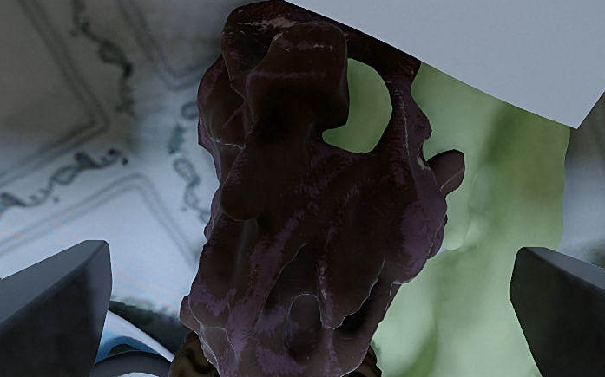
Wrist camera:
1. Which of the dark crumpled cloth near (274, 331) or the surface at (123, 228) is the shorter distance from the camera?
I'd say the dark crumpled cloth near (274, 331).
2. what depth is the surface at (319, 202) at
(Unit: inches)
It's 4.1 in away.
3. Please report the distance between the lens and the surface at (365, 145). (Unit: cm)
Around 11.6 cm.
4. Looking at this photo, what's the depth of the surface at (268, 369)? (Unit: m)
Somewhere near 0.101 m.
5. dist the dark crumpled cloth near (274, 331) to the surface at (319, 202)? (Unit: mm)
~24 mm
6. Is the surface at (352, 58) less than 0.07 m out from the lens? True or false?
False
